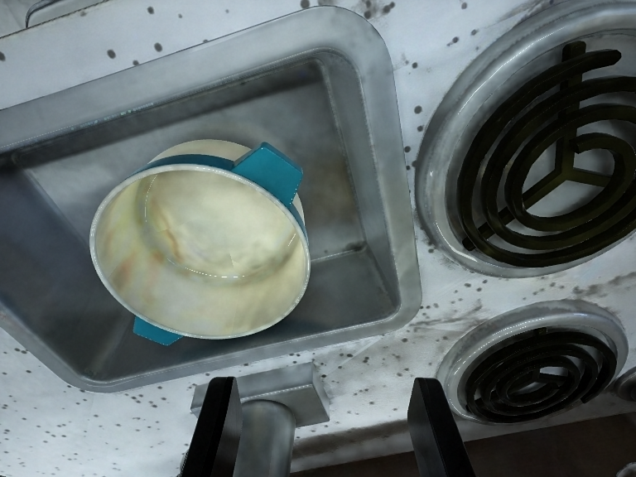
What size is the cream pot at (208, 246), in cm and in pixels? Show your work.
Real size ≈ 12.0 cm
Edge pixels: (90, 250), (306, 231)
Size in the image = √((306 − 90)² + (250 − 231)²) = 217 px
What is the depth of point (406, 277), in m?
0.200
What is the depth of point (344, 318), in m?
0.226
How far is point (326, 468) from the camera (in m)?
0.335
